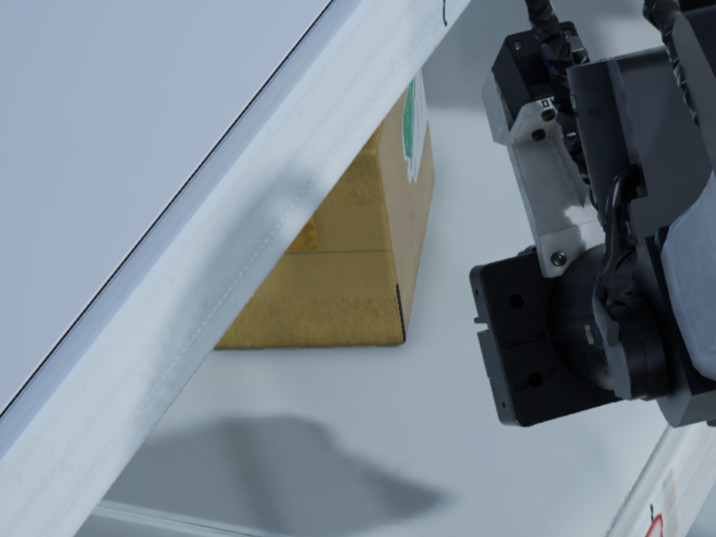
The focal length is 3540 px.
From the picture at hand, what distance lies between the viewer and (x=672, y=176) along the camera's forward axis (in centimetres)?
123.7

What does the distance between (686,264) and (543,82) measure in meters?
0.214

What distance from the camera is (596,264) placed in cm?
132.3

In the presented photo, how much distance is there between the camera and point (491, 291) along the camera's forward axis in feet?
4.410

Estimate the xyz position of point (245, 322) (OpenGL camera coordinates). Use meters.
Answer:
(-0.050, -0.024, -1.569)

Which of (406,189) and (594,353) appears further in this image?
(406,189)

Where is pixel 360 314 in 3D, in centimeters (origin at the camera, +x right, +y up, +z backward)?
(0.1, -2.0, -155.8)

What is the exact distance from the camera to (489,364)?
135.7 cm

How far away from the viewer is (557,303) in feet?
4.400

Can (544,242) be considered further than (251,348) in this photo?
No

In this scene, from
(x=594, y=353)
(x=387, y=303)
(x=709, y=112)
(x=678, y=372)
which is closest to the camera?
(x=709, y=112)

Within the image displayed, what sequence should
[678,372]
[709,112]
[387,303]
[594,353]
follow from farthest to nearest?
[387,303], [594,353], [678,372], [709,112]

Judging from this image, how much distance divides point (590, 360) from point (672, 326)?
0.499ft

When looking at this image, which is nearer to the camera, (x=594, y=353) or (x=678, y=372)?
(x=678, y=372)

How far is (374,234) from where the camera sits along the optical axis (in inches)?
60.31

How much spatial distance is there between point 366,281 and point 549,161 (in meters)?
0.202

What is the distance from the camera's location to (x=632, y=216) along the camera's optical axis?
1.236 metres

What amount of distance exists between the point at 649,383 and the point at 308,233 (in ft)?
1.200

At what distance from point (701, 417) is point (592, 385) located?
0.527 ft

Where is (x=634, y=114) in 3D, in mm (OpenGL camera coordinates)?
(97, 54, -1235)

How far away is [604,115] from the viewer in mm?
1259

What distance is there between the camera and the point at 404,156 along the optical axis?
157.8cm

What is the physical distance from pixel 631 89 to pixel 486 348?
6.29 inches
